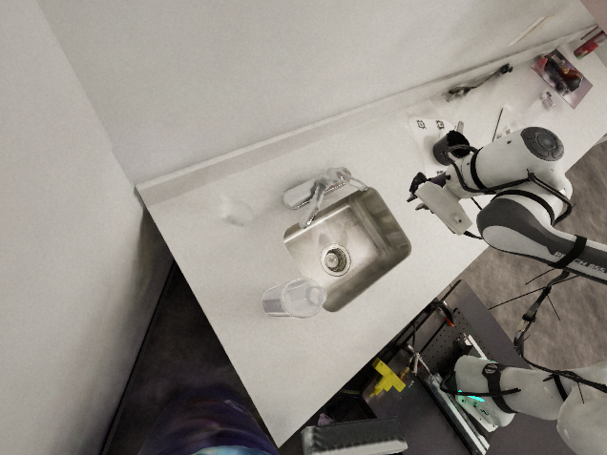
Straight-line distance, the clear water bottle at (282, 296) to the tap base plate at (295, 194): 0.37 m.
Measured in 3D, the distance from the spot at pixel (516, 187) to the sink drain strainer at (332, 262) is 0.59 m.
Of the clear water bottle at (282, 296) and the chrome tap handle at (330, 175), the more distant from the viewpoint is the chrome tap handle.
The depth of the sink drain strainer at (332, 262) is 0.96 m.
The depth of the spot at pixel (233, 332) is 0.63 m.
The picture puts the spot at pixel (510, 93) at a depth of 1.39 m.
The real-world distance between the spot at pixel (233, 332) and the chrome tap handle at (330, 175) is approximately 0.46 m.
